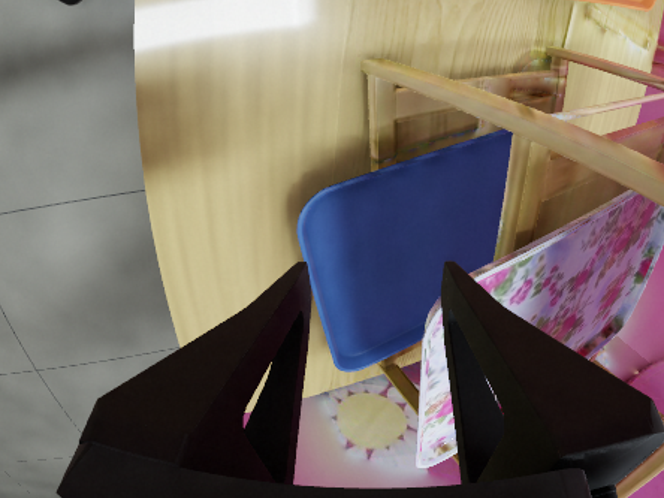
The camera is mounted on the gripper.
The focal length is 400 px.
fingertips—the wooden tray rack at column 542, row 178 distance? (in inches) Return JSON. -> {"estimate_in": 4.4}
I want to touch the surface at column 586, row 346. How should I move, in my own frame? (in inches) Return JSON. Use signs: + is right and up and forward. -> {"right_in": 8.6, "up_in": -9.5, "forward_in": 5.7}
How much should the hand move in the plane at right angles to the fingers to point right at the surface at column 389, row 335? (in inches) Return JSON. Use signs: + is right and up. -> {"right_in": 0.4, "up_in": -10.3}
